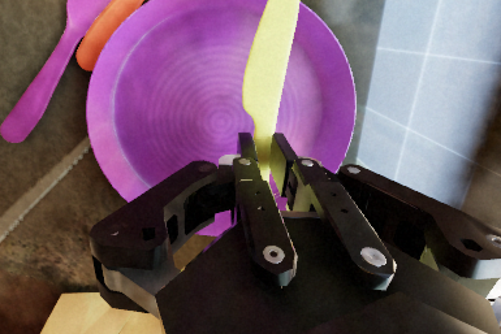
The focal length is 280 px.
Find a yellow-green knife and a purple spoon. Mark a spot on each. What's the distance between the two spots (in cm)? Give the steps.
Yellow-green knife: pixel (279, 13), depth ≈ 13.7 cm
Purple spoon: pixel (20, 121), depth ≈ 20.5 cm
Gap in the image plane ≈ 18.3 cm
Depth gap = 20.5 − 13.7 = 6.8 cm
Straight-line distance = √(gap in the image plane² + depth gap²) = √(18.3² + 6.8²) = 19.5 cm
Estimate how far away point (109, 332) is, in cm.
23.7
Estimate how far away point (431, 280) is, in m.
0.073
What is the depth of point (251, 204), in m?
0.089
